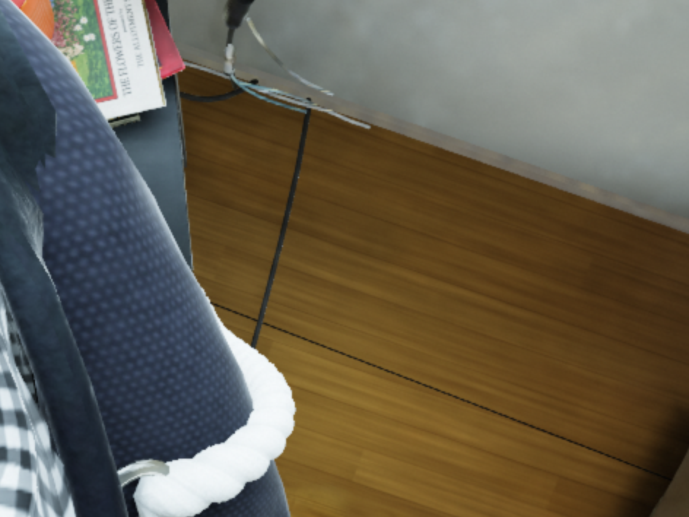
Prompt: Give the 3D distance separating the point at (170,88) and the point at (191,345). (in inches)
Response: 17.0 inches

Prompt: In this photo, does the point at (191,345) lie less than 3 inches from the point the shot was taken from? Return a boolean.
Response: false

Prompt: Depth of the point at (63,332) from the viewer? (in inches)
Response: 2.8 inches

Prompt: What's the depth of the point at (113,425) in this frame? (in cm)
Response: 10.2 centimetres

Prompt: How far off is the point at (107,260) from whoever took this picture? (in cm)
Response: 9.3 centimetres

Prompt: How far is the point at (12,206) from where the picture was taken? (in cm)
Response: 7.2 centimetres

